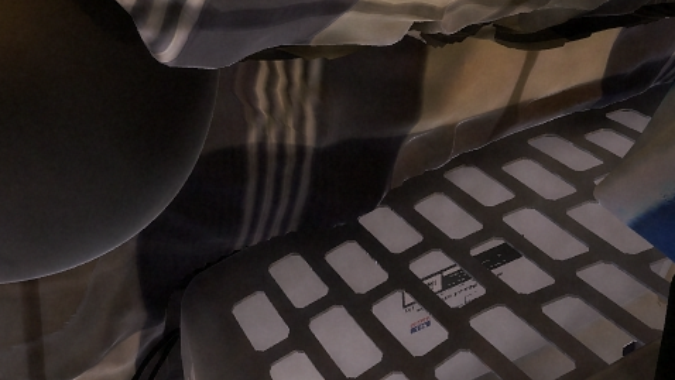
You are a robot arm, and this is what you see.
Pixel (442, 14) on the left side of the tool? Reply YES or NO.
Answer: NO
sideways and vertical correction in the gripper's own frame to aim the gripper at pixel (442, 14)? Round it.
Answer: You'd move 9 cm to the right and 3 cm down.
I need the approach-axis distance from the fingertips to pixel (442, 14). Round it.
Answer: Still 24 cm.
